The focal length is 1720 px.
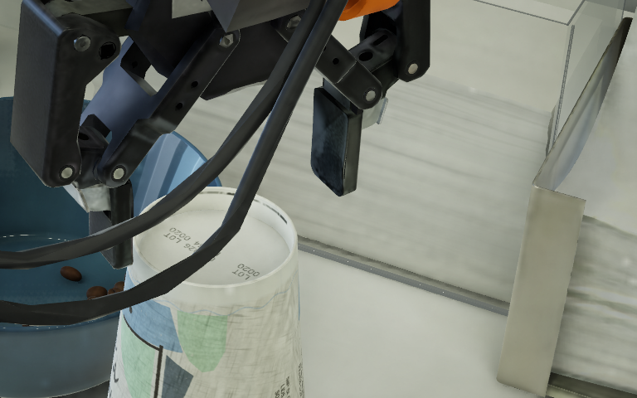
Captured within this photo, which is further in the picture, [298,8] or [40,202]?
[40,202]

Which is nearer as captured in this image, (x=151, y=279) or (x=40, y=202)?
(x=151, y=279)

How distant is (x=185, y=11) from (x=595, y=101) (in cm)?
33.9

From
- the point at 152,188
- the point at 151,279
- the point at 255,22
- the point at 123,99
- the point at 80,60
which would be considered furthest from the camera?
the point at 152,188

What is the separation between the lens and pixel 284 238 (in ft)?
2.08

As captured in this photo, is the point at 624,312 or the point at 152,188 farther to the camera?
the point at 152,188

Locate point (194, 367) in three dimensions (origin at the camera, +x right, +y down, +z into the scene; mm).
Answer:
(-44, 60, 611)

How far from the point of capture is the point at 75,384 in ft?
2.47

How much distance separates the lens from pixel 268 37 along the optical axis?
0.57 m

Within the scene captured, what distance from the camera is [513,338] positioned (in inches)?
30.49

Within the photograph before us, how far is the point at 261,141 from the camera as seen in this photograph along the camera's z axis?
423mm

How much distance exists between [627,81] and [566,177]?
2.62 inches

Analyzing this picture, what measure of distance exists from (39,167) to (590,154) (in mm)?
341

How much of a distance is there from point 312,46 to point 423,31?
0.18 metres

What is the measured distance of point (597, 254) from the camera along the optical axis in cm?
75.6

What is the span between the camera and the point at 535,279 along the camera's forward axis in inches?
29.63

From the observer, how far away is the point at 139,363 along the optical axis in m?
0.62

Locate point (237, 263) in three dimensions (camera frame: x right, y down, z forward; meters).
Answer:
(-0.029, 0.023, 0.621)

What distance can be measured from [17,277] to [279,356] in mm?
238

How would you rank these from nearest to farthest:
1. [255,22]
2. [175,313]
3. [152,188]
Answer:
[255,22], [175,313], [152,188]

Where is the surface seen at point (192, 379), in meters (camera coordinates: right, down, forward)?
(-0.045, 0.064, 0.613)

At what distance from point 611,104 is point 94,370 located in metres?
0.28

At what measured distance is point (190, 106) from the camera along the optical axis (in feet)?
1.83
